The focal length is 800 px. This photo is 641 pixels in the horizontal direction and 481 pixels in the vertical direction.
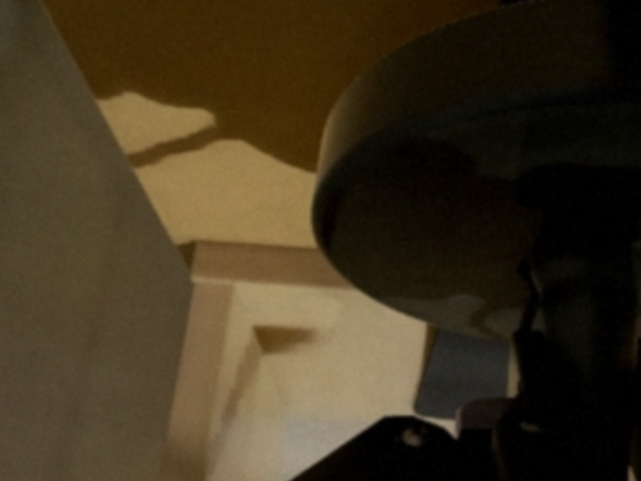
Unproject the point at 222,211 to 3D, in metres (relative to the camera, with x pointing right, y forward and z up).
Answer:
(-0.037, 0.310, 0.011)

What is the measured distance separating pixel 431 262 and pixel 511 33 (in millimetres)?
64

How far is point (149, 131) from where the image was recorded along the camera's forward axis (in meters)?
0.262

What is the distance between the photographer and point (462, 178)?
0.141m

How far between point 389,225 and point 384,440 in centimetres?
5.5

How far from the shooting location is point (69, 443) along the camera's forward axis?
23.41 inches

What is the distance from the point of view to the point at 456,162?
0.137 metres

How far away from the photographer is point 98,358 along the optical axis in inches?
24.44

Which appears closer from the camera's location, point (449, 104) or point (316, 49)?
point (449, 104)

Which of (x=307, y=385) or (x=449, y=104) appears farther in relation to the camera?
(x=307, y=385)

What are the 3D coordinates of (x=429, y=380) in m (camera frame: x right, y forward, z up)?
(0.059, 0.423, -0.075)

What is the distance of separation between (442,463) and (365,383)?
0.344m

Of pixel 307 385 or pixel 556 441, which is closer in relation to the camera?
pixel 556 441

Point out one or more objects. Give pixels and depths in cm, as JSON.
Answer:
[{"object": "black gooseneck desk lamp", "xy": [460, 191], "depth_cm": 14.6}]

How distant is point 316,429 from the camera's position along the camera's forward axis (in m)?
0.589

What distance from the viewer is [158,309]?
635 mm

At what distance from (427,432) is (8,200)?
0.629 meters

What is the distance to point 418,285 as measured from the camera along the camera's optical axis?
0.189 metres
